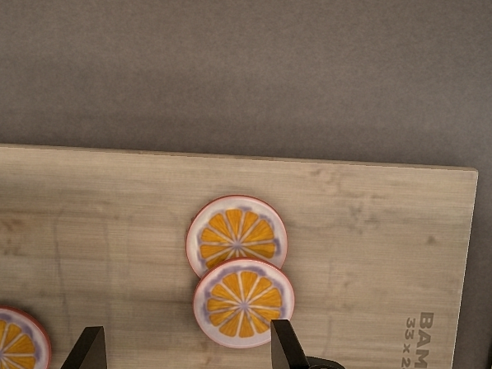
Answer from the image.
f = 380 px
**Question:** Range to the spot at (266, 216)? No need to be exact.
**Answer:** 0.20 m

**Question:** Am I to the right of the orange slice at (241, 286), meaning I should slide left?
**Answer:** Nope

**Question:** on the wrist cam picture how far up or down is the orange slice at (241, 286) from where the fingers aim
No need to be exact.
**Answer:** 0.01 m up

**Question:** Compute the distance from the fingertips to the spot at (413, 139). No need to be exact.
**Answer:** 0.17 m

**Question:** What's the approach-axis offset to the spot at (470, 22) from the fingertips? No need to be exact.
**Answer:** 0.07 m

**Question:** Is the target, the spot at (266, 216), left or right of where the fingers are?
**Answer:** Right

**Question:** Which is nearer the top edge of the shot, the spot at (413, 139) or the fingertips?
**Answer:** The spot at (413, 139)

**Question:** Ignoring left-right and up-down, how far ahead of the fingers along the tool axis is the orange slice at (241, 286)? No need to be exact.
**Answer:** 0.04 m

